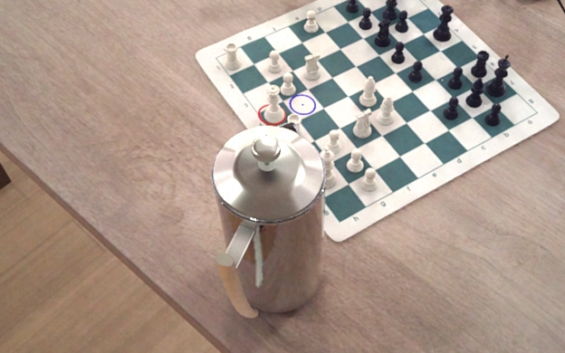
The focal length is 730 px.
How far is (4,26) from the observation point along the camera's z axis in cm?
104.0

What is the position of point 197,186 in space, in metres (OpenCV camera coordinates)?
(-0.102, 0.012, 0.879)

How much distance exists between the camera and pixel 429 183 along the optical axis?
870mm

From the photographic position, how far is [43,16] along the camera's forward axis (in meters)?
1.049

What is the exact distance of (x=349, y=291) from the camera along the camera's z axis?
0.797 metres

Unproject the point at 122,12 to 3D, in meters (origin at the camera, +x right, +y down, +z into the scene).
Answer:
(-0.230, -0.237, 1.051)

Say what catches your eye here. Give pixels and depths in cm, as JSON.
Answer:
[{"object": "metal container", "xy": [253, 276], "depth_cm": 72.5}]

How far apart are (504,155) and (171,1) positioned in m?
0.523

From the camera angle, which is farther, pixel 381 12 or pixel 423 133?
pixel 381 12

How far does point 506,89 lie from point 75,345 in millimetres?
1057

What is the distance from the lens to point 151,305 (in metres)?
1.597

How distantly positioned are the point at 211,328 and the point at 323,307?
0.122 metres

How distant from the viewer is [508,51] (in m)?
0.992

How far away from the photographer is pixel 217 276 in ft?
2.665

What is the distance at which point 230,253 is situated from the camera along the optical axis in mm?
630

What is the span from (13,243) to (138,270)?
0.982 meters
